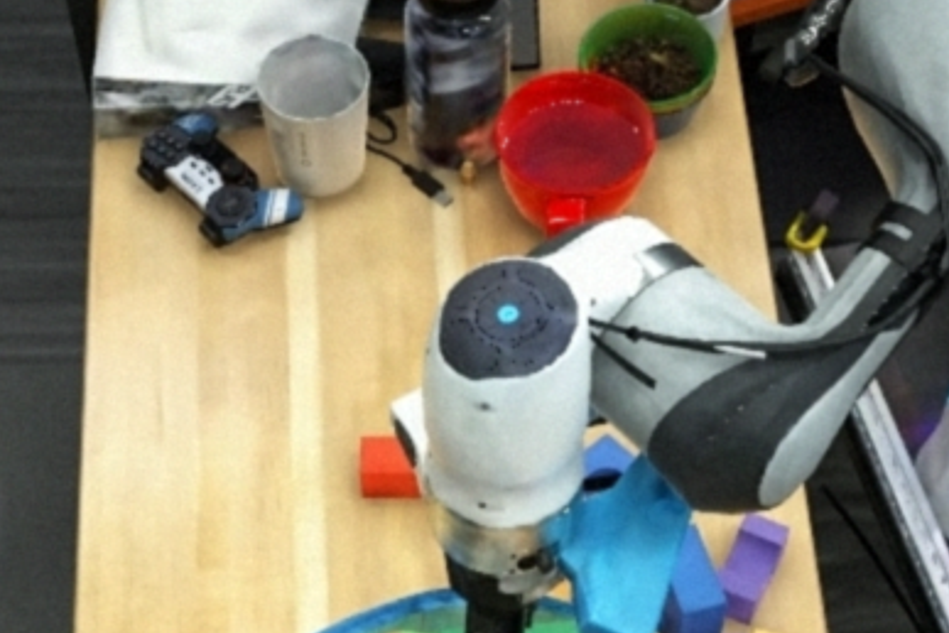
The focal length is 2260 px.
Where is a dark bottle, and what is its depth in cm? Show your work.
Position in the image: (462, 72)
Edge pixels: (407, 78), (509, 78)
Apparent size = 509 - 407 = 102 px
Actual size ~ 8.9 cm
Distance from the camera = focal length * actual size / apparent size = 2260 * 8.9 / 102 = 197.2 cm
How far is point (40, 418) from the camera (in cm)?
319.6
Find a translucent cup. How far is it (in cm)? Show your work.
Position in the image: (295, 109)
Edge pixels: (312, 37), (312, 198)
Apparent size = 198 - 37 = 161 px
Actual size ~ 14.1 cm
Distance from the camera = focal length * actual size / apparent size = 2260 * 14.1 / 161 = 197.9 cm
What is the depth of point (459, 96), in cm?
194.9
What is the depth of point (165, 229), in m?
2.020
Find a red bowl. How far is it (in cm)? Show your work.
Position in the image: (567, 133)
Edge pixels: (500, 173), (652, 121)
Apparent size = sqrt((652 - 500)**2 + (173 - 121)**2) = 161 px
Actual size ~ 14.0 cm
Distance from the camera = focal length * actual size / apparent size = 2260 * 14.0 / 161 = 196.5 cm
